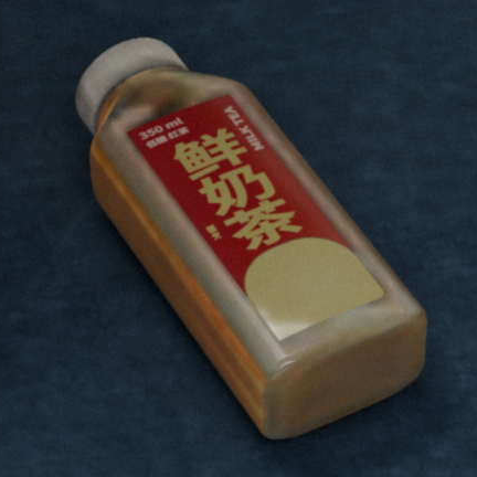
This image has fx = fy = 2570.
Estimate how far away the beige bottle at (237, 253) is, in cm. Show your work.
Real size ≈ 6.5 cm
Edge pixels: (169, 302), (328, 190)
Apparent size = sqrt((328 - 169)^2 + (302 - 190)^2) = 194 px
Depth = focal length * real size / apparent size = 2570 * 6.5 / 194 = 86.1 cm
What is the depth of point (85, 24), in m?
0.974
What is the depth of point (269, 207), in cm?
85.3
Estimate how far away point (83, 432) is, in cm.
83.7
